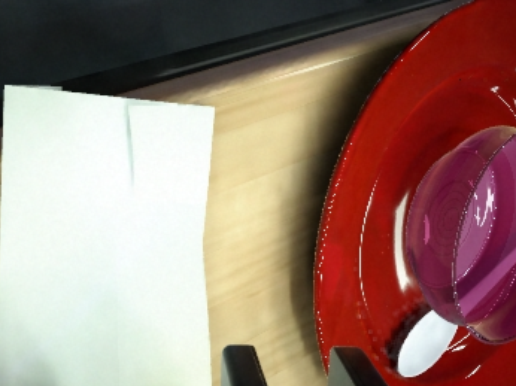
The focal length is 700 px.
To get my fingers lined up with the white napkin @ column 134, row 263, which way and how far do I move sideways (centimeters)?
Left by 3.9 cm.
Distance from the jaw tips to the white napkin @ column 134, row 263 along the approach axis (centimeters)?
Approx. 12.6 cm.
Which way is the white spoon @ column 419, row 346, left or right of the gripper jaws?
Right.
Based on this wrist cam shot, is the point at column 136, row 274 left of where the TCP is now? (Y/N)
Y.
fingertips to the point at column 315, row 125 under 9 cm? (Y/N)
N.
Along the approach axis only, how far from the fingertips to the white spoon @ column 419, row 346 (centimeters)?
Approx. 22.9 cm.
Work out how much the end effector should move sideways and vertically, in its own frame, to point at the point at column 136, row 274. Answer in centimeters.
Left by 3.9 cm, then down by 1.2 cm.
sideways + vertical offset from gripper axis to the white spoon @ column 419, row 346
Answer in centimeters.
Right by 12.2 cm, then down by 8.9 cm.
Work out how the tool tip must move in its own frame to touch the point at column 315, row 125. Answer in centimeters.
Right by 4.6 cm, then up by 4.3 cm, then forward by 18.8 cm.
